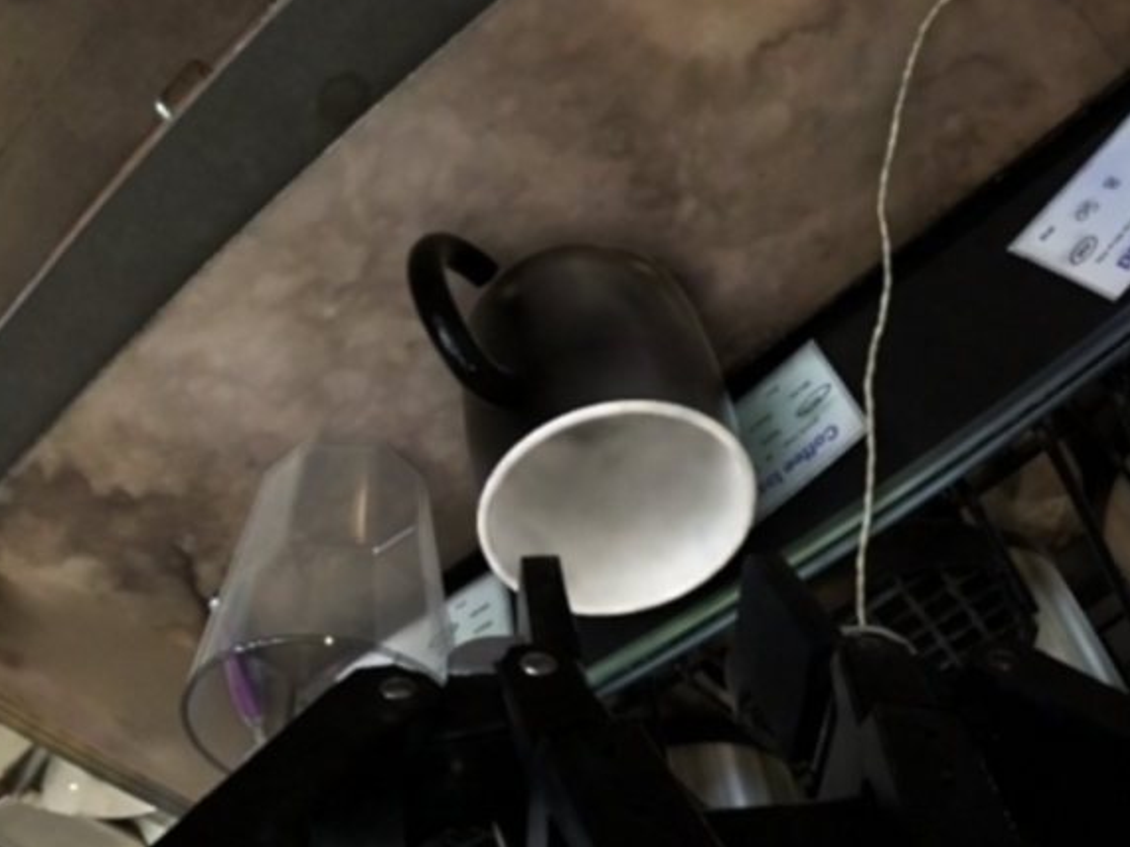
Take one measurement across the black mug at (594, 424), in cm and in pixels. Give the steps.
Real size ≈ 12.1 cm
Endpoints: (544, 249), (646, 607)
Size in the image = √((646 − 544)² + (607 − 249)²) = 372 px
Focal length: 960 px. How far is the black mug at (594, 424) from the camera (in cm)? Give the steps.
Distance from the camera = focal length × real size / size in the image = 960 × 12.1 / 372 = 31.2 cm
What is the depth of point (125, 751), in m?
0.493
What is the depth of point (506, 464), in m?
0.256
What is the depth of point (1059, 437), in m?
0.378
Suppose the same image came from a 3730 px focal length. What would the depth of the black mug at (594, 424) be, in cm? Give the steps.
Distance from the camera = focal length × real size / size in the image = 3730 × 12.1 / 372 = 121.3 cm
